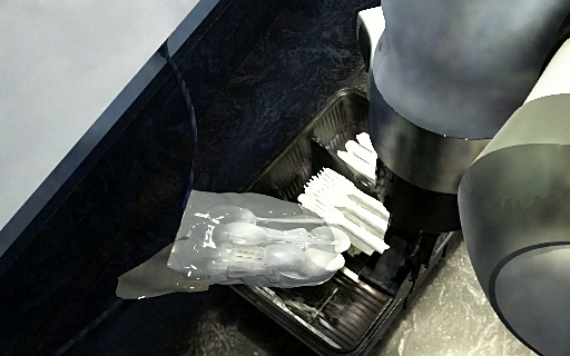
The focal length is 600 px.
<question>What's the distance to the disposable fork near column 341, row 185 from the camera position?
[A] 572.4 centimeters
[B] 145.9 centimeters
[C] 288.9 centimeters
[D] 73.6 centimeters</question>
<answer>[D]</answer>
<question>Looking at this photo, what's the depth of point column 559, row 205?
[A] 14.9 centimeters
[B] 31.8 centimeters</question>
<answer>[A]</answer>
<question>Find the distance between point column 52, row 335 and the disposable fork near column 341, row 185.
[A] 161.9 centimeters
[B] 80.5 centimeters
[C] 325.6 centimeters
[D] 40.0 centimeters</question>
<answer>[D]</answer>
<question>I'm trying to tell which is farther from the camera, point column 422, row 299 or point column 404, row 127.
[A] point column 404, row 127
[B] point column 422, row 299</question>
<answer>[B]</answer>
<question>how far away is point column 404, row 127 from point column 175, row 79
[A] 28.5 centimeters
[B] 59.7 centimeters</question>
<answer>[B]</answer>
<question>Which one is more distant from the lens: point column 175, row 79 or point column 315, row 305?
[A] point column 315, row 305
[B] point column 175, row 79</question>
<answer>[B]</answer>
<question>From point column 334, row 99, how far is point column 315, row 305?
[A] 55.6 centimeters
[B] 27.0 centimeters
[C] 114.5 centimeters</question>
<answer>[B]</answer>
